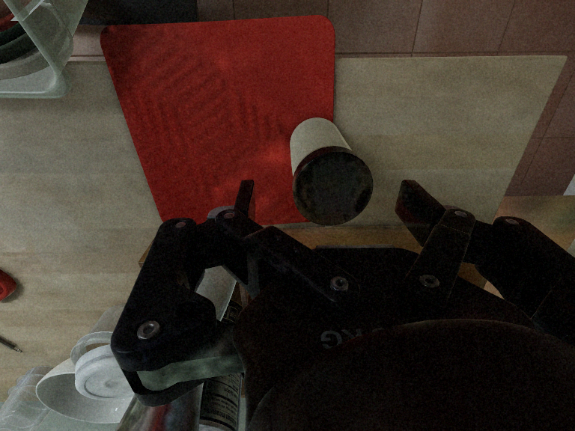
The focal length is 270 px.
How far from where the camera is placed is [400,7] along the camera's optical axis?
935mm

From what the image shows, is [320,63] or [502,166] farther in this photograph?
[502,166]

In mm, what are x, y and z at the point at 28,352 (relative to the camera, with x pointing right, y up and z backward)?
(-397, -211, -417)

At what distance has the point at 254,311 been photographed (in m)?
0.074

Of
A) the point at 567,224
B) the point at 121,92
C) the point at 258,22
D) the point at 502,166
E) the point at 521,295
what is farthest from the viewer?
the point at 567,224

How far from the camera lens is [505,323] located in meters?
0.044

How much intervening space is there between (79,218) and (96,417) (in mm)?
348

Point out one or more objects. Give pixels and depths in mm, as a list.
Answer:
- small clear plastic container (45,370): 427 mm
- large translucent plastic bin (63,19): 205 mm

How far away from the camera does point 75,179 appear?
27.5cm

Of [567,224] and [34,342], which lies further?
[567,224]

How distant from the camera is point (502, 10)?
94.4 cm

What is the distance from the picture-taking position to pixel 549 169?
1.252m

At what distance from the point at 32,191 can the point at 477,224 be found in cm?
38.4

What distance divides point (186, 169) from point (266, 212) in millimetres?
92

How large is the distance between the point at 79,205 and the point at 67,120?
3.56 inches

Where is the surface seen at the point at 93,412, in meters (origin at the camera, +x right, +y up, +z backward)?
(-0.308, -0.313, -0.431)

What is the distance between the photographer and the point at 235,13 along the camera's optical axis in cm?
93.2

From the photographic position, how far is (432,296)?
2.86 inches
